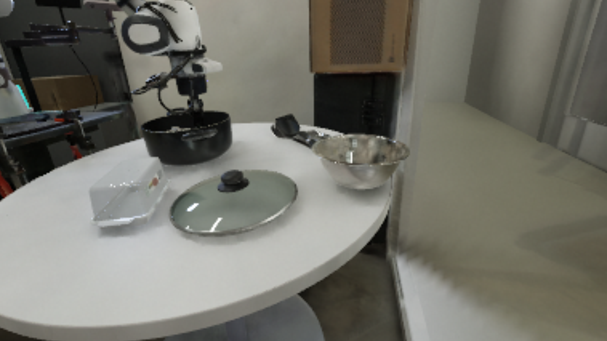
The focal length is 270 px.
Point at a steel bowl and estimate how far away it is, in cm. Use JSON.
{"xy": [345, 154], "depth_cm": 65.6}
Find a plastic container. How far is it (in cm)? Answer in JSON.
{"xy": [111, 194], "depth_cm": 44.7}
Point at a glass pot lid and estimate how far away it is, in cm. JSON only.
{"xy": [210, 212], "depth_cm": 45.3}
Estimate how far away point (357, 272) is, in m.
1.268
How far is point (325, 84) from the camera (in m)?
1.173
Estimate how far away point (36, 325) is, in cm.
30.3
